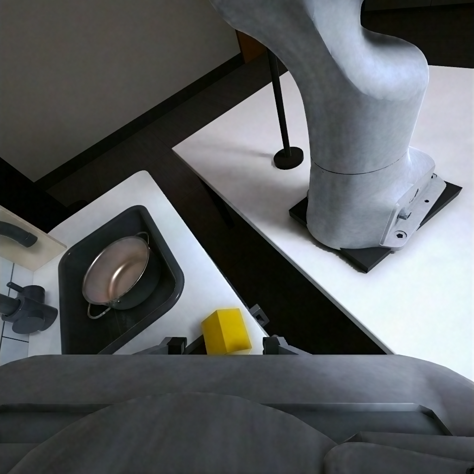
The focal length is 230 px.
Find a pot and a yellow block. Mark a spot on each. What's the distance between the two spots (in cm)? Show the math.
Pot: pixel (108, 276), depth ≈ 40.8 cm
Yellow block: pixel (232, 331), depth ≈ 20.4 cm
Offset in the image plane ≈ 22.8 cm
Depth offset = 40.8 − 20.4 = 20.4 cm
Distance = √(offset in the image plane² + depth offset²) = √(22.8² + 20.4²) = 30.6 cm
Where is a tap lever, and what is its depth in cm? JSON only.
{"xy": [31, 287], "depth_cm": 32.8}
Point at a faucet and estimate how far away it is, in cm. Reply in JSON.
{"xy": [29, 239], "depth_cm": 34.5}
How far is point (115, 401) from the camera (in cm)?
7.8
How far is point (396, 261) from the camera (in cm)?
33.6
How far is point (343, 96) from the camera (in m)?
0.197
